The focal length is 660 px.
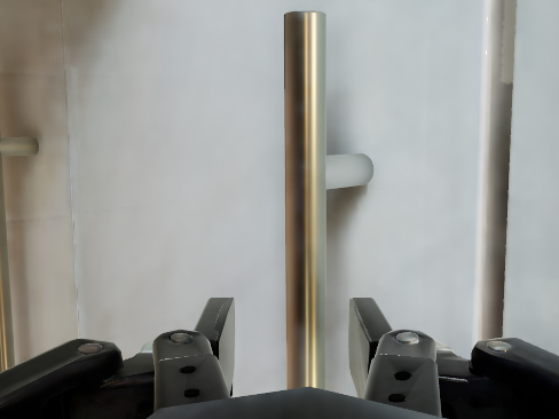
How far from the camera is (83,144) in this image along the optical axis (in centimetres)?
33.7

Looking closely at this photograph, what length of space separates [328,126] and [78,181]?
6.89 inches

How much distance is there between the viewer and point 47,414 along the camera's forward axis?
13.1cm

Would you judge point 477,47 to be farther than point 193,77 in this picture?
No

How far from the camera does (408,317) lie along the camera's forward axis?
0.666ft

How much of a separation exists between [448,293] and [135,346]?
0.590 feet

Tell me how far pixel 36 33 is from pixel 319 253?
0.829ft

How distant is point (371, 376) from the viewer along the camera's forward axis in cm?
11.2

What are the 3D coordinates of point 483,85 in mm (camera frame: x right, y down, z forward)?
(55, -33, 178)

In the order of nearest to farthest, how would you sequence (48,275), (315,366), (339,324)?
(315,366) → (339,324) → (48,275)

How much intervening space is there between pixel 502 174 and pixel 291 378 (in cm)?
8.5

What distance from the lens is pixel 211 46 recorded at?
257mm

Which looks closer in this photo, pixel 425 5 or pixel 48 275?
pixel 425 5

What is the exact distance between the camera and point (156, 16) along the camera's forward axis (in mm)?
281

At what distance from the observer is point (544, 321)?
0.572ft

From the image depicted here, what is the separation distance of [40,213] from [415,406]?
328mm

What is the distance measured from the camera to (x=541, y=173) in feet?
0.561

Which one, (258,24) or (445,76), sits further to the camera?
(258,24)

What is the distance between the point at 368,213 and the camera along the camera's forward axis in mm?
210

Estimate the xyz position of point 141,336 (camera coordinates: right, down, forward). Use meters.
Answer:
(-0.066, 0.060, 0.316)

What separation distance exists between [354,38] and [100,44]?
156 millimetres

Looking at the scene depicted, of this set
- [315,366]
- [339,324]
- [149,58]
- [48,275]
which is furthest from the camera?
[48,275]

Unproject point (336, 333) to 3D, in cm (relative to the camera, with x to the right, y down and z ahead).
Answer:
(1.9, 4.2, 22.5)
